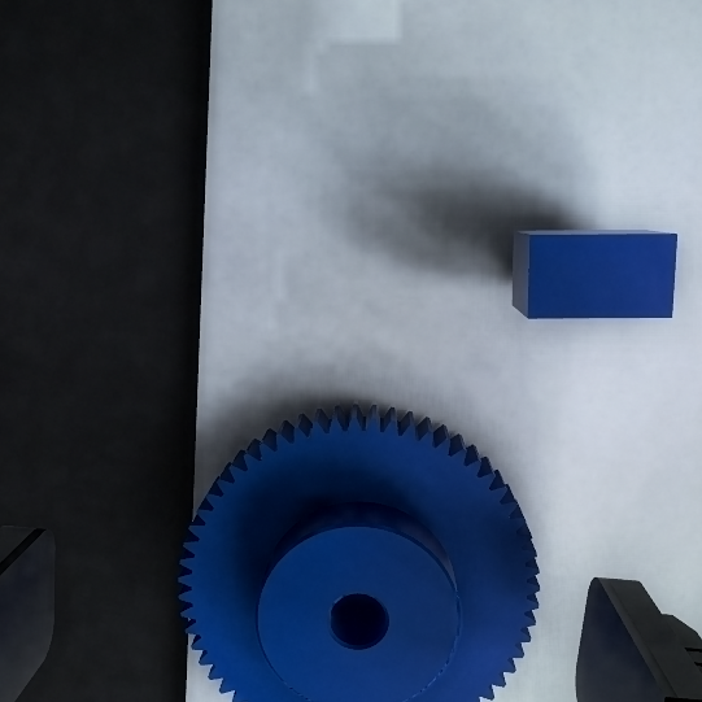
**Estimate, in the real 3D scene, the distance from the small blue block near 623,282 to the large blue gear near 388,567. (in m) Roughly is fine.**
That's roughly 0.06m.

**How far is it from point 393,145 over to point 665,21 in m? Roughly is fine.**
Close to 0.05m.

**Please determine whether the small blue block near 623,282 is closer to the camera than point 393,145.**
Yep.

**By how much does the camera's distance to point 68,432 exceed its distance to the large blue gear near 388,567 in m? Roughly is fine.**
About 0.03m further away.

